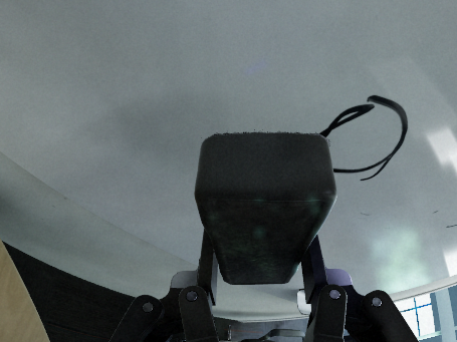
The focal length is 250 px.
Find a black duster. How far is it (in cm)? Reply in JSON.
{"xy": [276, 178], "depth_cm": 8.2}
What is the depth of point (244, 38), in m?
0.115
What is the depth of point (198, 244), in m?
0.332
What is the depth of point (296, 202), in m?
0.083
